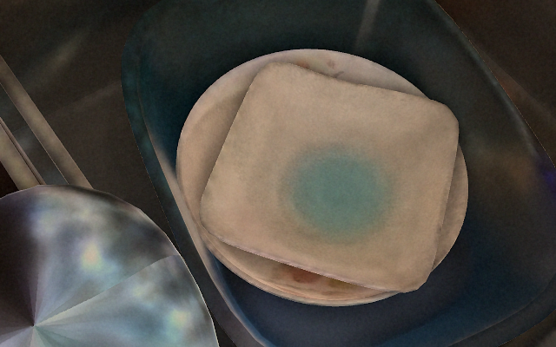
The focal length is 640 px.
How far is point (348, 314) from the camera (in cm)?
45.1
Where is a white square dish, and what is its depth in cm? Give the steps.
Position in the image: (368, 206)
Endpoints: (221, 148), (446, 205)
Span in the image = sqrt((446 - 221)^2 + (205 - 148)^2) = 232 px
Real span ≈ 16.4 cm
Distance from the camera = focal length * real span / span in the image = 640 * 16.4 / 232 = 45.2 cm
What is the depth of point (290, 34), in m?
0.514
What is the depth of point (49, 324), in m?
0.231
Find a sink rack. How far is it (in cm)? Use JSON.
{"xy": [73, 172], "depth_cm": 32.1}
